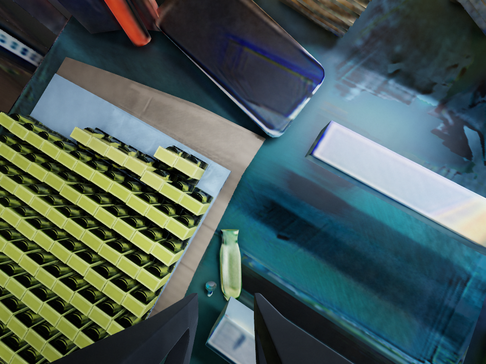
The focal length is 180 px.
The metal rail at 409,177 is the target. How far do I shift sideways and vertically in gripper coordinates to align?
9.2 cm right, 6.3 cm up
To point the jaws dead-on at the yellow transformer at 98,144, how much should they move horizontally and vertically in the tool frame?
12.0 cm left, 9.1 cm up
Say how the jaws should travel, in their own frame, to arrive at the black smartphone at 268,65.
3.2 cm right, 16.4 cm up, 8.7 cm forward
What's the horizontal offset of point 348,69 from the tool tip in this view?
10.9 cm right
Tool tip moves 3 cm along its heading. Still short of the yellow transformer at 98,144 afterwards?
Yes
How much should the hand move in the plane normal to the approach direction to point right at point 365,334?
11.3 cm right, 7.2 cm down
